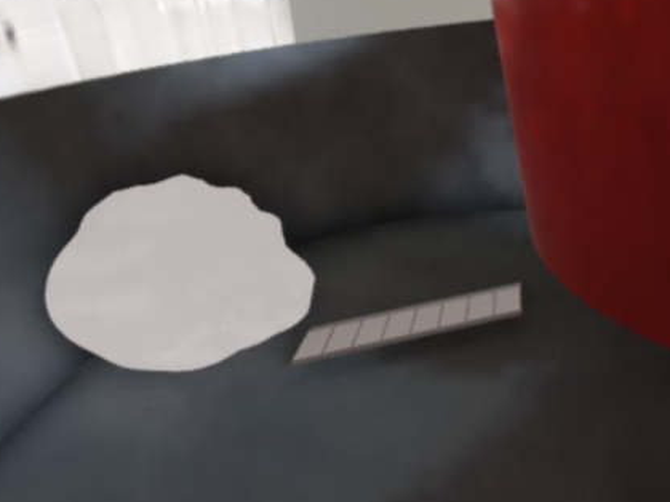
Q: Checking: how far is the surface at (178, 325) from the small grey blade at (477, 312)?
1. 0.107 m
2. 0.233 m
3. 0.049 m
4. 0.508 m
A: 3
Q: How far off is the surface at (11, 167) from whoever took this picture?
1. 0.123 m
2. 0.085 m
A: 2
Q: Which is farther from the spot the photo was taken from, the surface at (32, 482) or the surface at (64, 159)?
1. the surface at (32, 482)
2. the surface at (64, 159)
A: 2
Q: Determine whether the surface at (646, 354) is located at a distance greater than 0.2 m from the camera.
1. Yes
2. No
A: 2
Q: I'd like the distance from the camera to the small grey blade at (477, 312).
1. 0.191 m
2. 0.087 m
A: 2
Q: What depth does the camera see the surface at (98, 261) at?
1. 0.042 m
2. 0.010 m
3. 0.086 m
4. 0.021 m
A: 3
